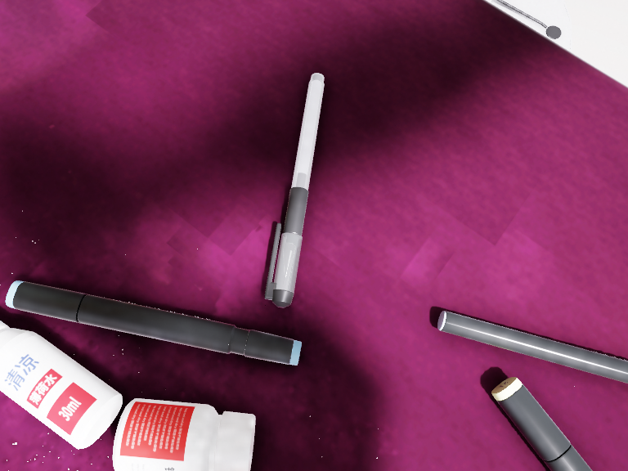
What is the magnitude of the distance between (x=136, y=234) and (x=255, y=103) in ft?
0.34

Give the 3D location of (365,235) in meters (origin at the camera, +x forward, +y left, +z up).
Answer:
(0.272, -0.029, 0.000)

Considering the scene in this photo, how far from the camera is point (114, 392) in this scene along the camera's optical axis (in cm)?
22.4

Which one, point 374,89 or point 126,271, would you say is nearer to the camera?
point 126,271

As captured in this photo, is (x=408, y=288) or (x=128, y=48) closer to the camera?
(x=408, y=288)

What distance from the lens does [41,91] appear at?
288 millimetres

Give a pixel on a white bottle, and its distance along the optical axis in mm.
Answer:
[11, 371], 213 mm

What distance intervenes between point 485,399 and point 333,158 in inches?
6.04

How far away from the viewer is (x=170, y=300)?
10.02 inches

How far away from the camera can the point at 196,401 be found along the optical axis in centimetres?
24.0

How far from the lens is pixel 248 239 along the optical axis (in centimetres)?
26.7

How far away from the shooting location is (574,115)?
0.30 metres

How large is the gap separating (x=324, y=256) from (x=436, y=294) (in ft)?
0.21

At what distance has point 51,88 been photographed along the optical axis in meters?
0.29

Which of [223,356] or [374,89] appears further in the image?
[374,89]

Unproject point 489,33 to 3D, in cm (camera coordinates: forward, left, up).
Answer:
(31.8, -11.4, 13.1)

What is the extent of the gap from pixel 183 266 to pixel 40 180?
0.10m

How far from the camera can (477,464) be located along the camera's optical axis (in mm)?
239

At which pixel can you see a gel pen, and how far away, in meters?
(311, 132), 0.278 meters

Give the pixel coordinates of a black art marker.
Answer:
[115,314]
